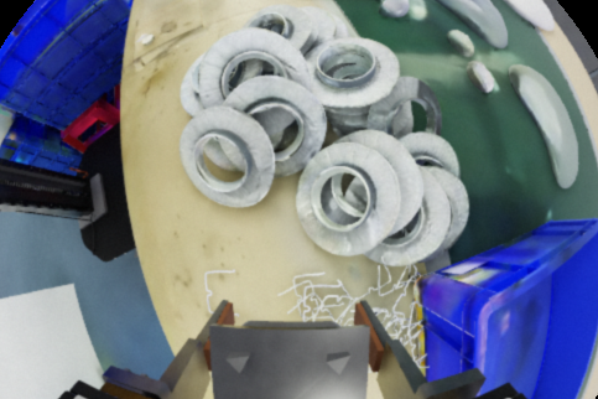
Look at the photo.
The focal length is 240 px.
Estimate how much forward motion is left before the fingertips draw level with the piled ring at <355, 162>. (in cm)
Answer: In the pointing direction, the distance still to close between the jaws and the piled ring at <355, 162> is 12.5 centimeters.
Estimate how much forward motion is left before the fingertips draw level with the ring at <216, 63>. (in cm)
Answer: In the pointing direction, the distance still to close between the jaws and the ring at <216, 63> is 11.1 centimeters.
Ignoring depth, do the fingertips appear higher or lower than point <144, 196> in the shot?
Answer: In the shot, the fingertips appear lower than point <144, 196>.
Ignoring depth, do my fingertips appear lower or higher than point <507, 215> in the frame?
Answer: The fingertips are lower in the frame.
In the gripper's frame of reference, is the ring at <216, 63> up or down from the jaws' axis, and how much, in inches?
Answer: For the arm to point straight at the ring at <216, 63>, its up/down shift in the gripper's own frame is 8.4 inches up.
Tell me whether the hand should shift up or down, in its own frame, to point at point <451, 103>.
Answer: For pointing at point <451, 103>, the required vertical shift in the end effector's frame is up.
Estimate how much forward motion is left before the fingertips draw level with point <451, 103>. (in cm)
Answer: In the pointing direction, the distance still to close between the jaws and point <451, 103> is 20.4 centimeters.
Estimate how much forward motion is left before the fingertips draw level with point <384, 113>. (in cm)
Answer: In the pointing direction, the distance still to close between the jaws and point <384, 113> is 13.6 centimeters.
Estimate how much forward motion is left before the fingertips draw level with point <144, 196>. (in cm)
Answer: In the pointing direction, the distance still to close between the jaws and point <144, 196> is 18.1 centimeters.
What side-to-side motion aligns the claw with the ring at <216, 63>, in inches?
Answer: For the fingers to line up with the ring at <216, 63>, the hand should shift 3.4 inches left.
